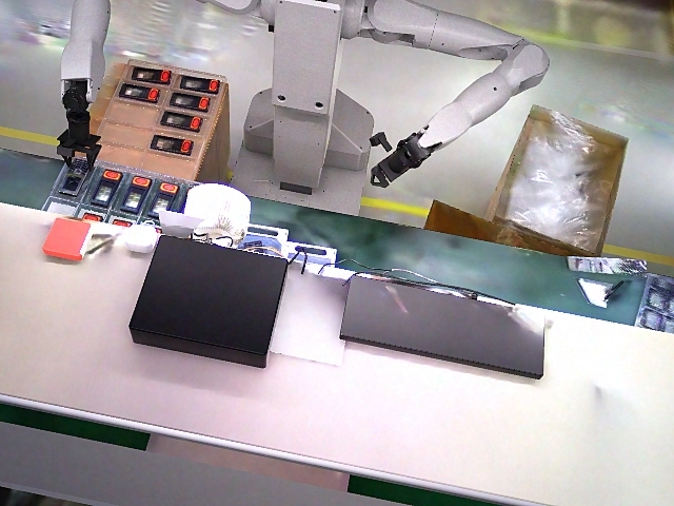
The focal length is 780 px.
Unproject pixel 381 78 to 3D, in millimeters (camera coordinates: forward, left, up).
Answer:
(3655, -209, 815)

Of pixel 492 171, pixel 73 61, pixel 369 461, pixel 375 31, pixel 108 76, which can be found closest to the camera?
pixel 369 461

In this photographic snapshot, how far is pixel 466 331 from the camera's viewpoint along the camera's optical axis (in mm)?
1621

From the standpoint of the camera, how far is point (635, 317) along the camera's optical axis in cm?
218.7

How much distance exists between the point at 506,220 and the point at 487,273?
0.39m

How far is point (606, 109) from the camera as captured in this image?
368.5 centimetres

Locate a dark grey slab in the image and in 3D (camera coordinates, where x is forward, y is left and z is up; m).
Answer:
(444, 317), at (1.633, -0.225, -0.135)

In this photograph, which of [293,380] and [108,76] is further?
[108,76]

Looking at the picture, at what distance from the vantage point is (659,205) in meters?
3.40

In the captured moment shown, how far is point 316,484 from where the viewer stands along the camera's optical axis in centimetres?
164.1

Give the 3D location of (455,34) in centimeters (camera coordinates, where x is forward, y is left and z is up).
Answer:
(222.6, -33.6, 62.0)

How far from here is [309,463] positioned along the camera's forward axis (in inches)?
59.13

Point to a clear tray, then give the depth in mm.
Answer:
(127, 138), 2405 mm

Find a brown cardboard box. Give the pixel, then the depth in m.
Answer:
[220, 136], 2.606 m

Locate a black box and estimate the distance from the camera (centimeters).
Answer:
(209, 292), 155.7 centimeters

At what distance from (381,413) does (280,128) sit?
1.36m

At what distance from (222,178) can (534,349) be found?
1574 millimetres

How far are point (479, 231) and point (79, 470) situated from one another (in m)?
2.02

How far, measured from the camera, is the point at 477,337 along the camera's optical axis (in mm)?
1616

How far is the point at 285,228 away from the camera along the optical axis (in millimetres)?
2234

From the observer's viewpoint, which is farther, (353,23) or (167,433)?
(353,23)
